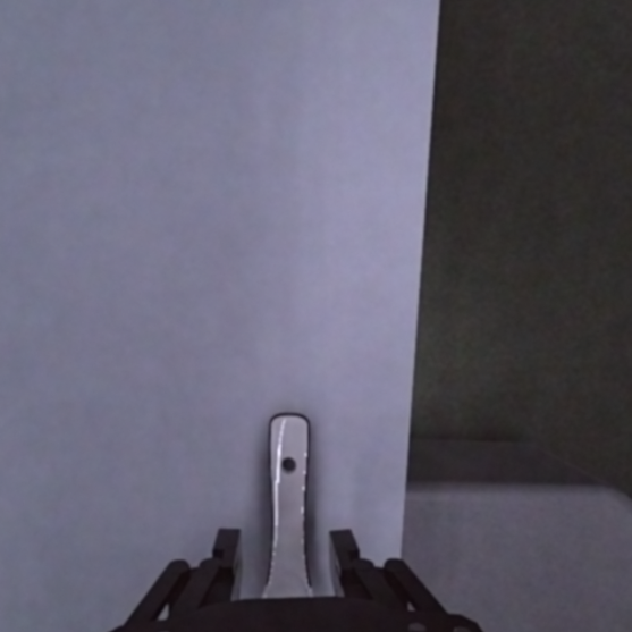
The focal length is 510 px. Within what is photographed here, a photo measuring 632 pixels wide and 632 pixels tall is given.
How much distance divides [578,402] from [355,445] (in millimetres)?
776

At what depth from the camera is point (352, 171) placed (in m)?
0.214

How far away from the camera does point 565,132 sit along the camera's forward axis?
2.788 feet

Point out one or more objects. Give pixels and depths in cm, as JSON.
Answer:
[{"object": "white soup spoon", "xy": [291, 427], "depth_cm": 21.0}]

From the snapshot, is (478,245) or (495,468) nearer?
(495,468)

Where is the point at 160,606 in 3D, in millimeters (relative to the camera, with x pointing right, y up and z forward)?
(-42, -79, 138)

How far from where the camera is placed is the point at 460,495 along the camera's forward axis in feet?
1.980

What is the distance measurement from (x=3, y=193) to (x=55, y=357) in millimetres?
70

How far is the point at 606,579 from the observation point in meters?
0.627

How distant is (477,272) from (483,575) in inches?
17.35

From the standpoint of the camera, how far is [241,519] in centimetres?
21.4

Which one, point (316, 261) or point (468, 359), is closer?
point (316, 261)

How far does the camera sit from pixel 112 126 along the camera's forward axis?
0.202 m

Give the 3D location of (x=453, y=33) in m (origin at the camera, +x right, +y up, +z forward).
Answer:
(0.215, 0.448, 0.823)

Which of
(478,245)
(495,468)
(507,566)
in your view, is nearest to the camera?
(507,566)

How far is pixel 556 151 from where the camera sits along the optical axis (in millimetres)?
850

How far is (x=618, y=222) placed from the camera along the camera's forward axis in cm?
86.6

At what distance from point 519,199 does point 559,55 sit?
236 millimetres
